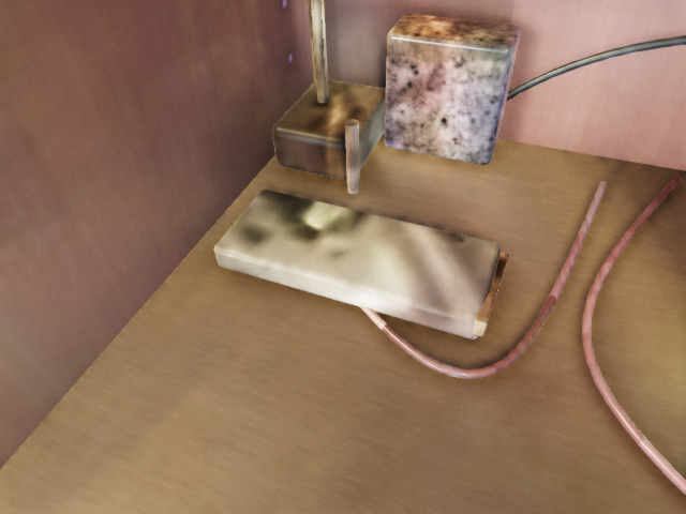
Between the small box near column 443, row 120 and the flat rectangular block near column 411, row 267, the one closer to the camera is the flat rectangular block.
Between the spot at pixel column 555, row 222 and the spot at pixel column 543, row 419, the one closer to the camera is the spot at pixel column 543, row 419.
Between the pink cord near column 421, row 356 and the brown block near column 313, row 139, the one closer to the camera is the pink cord.
